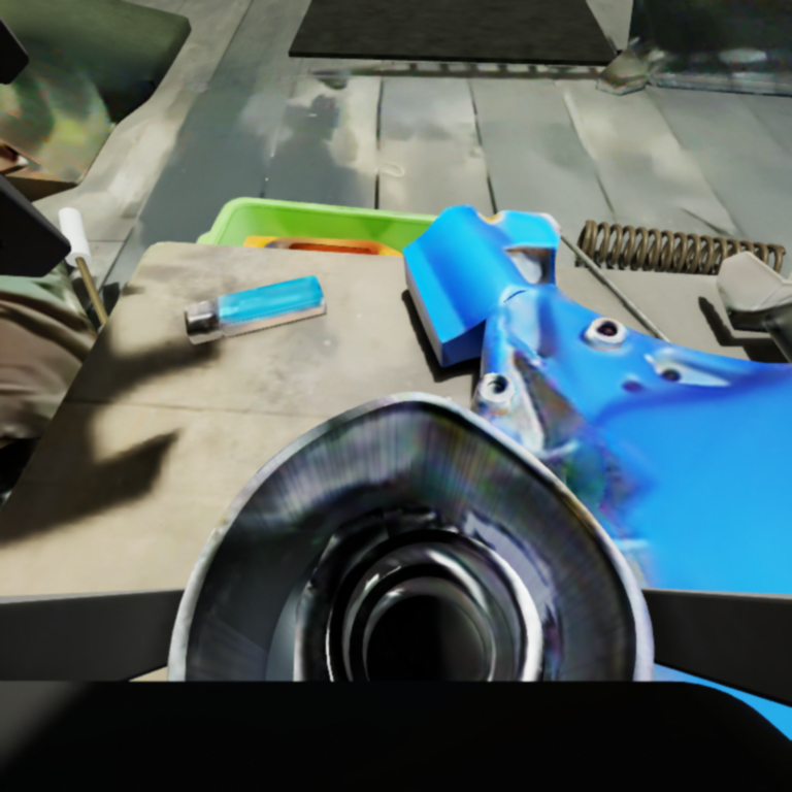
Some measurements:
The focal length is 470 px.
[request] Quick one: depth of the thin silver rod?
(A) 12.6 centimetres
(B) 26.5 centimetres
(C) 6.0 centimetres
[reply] (B)
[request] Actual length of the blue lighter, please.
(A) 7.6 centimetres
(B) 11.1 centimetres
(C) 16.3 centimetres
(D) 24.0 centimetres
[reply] (A)
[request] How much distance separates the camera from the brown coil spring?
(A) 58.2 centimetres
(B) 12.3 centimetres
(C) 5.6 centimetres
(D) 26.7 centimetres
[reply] (A)
